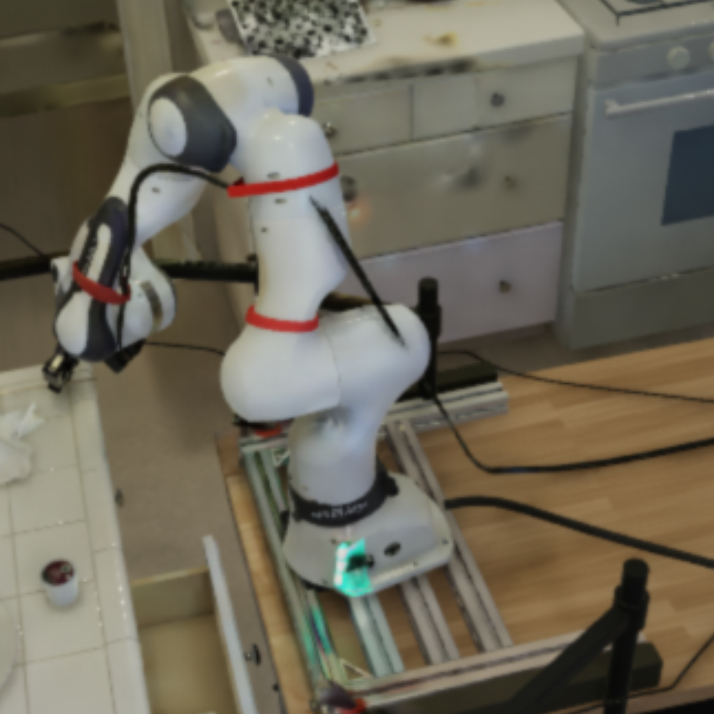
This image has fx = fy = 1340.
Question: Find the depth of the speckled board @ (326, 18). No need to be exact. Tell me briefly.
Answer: 2.9 m from the camera.

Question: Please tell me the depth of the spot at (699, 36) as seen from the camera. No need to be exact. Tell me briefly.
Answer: Looks like 3.0 m.

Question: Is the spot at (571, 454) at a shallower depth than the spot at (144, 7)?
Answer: yes

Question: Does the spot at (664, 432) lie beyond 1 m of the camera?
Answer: yes

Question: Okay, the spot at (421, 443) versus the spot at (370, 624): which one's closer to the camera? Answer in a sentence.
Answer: The spot at (370, 624) is the nearer one.

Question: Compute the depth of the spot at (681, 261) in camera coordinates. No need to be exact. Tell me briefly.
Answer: Close to 3.4 m.

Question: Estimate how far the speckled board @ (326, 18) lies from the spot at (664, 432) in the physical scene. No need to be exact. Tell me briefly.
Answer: 1.3 m or so.

